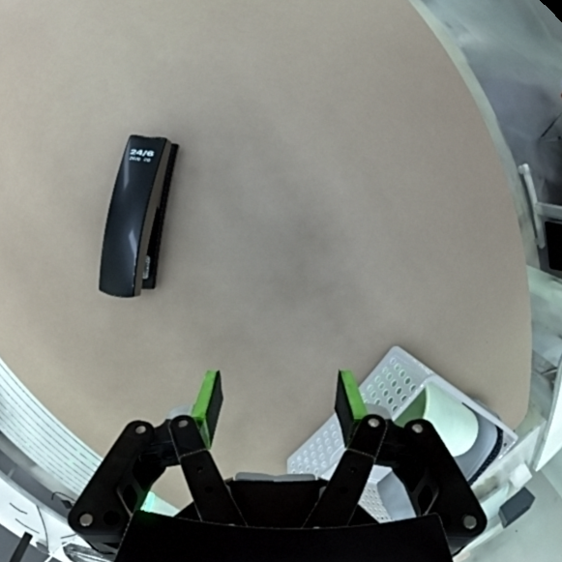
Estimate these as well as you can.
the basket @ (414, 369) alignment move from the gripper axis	Right by 4.8 in, down by 1.4 in
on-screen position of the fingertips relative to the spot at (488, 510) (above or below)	Above
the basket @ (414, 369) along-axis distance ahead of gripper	2.3 in
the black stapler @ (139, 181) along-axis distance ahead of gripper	1.7 in
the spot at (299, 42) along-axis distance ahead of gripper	3.9 in
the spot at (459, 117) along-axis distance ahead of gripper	4.6 in
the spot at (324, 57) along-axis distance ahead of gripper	4.0 in
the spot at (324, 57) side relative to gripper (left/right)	Right
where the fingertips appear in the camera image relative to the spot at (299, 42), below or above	Below
